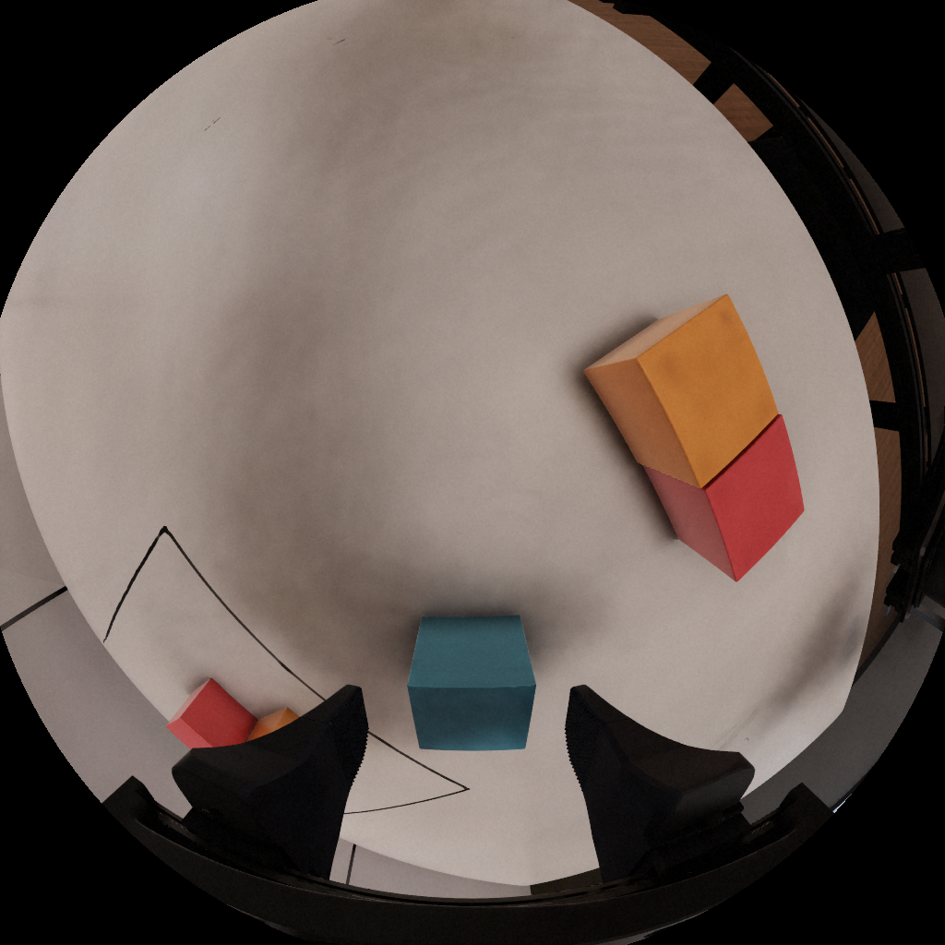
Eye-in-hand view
Seen from the gripper's frame, the fingertips reach the point at [496, 846] by moving 2.7 cm right, 29.7 cm down and 9.4 cm forward.
Projected onto the approach axis, the distance from the fingertips to the point at [110, 504] comes to 1.9 cm.
To line up on the point at [581, 838], the camera view shows the gripper should go down.
Relative to my fingers, the point at [110, 504] is on my left.
